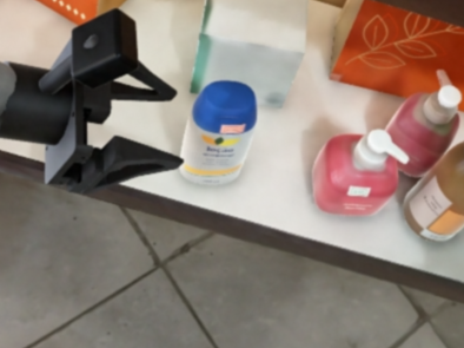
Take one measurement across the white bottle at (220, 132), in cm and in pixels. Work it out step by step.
Actual span ≈ 5.7 cm
Edge pixels: (187, 124), (251, 140)
Span in pixels = √((251 − 187)² + (140 − 124)²) = 66 px
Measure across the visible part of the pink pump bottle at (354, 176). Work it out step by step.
Actual span ≈ 8.2 cm
Edge pixels: (314, 162), (395, 190)
Span in pixels = √((395 − 314)² + (190 − 162)²) = 86 px
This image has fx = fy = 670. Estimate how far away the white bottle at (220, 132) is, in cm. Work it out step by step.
Distance = focal length × actual span / span in pixels = 670 × 5.7 / 66 = 57.9 cm
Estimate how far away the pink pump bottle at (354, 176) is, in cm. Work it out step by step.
Distance = focal length × actual span / span in pixels = 670 × 8.2 / 86 = 63.9 cm
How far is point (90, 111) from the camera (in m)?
0.498
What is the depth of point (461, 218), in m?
0.605
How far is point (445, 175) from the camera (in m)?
0.583
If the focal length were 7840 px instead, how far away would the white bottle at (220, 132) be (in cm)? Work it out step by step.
Distance = focal length × actual span / span in pixels = 7840 × 5.7 / 66 = 677.1 cm
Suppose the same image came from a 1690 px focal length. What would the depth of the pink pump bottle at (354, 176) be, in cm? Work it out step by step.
Distance = focal length × actual span / span in pixels = 1690 × 8.2 / 86 = 161.1 cm
